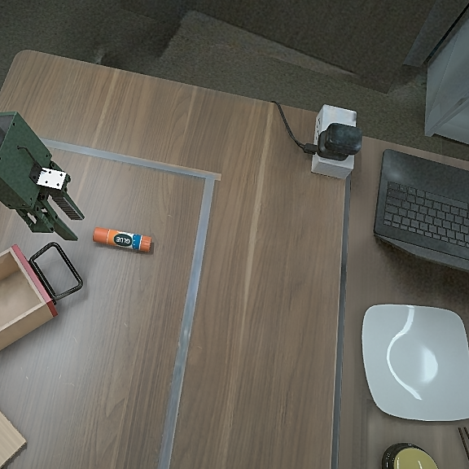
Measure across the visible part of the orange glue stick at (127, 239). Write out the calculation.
Physical size: about 7.9 cm
Endpoints: (107, 236), (150, 244)
Apparent size = sqrt((150 - 107)^2 + (244 - 236)^2) = 44 px
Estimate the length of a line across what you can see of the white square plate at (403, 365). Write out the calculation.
Physical size: about 20.9 cm
Endpoints: (420, 306), (420, 419)
Apparent size = 419 - 306 = 113 px
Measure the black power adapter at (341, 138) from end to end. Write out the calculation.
Physical size: about 6.7 cm
Endpoints: (325, 135), (361, 142)
Apparent size = sqrt((361 - 325)^2 + (142 - 135)^2) = 37 px
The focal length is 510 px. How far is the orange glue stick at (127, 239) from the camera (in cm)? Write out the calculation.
Depth = focal length * physical size / apparent size = 510 * 7.9 / 44 = 91.6 cm
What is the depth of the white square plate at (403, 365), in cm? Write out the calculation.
Depth = focal length * physical size / apparent size = 510 * 20.9 / 113 = 94.3 cm
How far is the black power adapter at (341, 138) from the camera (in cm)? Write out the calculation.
Depth = focal length * physical size / apparent size = 510 * 6.7 / 37 = 92.4 cm
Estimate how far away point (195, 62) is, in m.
2.25
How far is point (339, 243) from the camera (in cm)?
97.9
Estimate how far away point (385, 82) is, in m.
2.21
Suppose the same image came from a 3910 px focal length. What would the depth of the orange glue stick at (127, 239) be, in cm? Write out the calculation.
Depth = focal length * physical size / apparent size = 3910 * 7.9 / 44 = 702.0 cm
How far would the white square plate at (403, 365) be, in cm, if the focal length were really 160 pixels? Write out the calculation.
Depth = focal length * physical size / apparent size = 160 * 20.9 / 113 = 29.6 cm
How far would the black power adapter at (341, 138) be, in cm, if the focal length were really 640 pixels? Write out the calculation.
Depth = focal length * physical size / apparent size = 640 * 6.7 / 37 = 115.9 cm
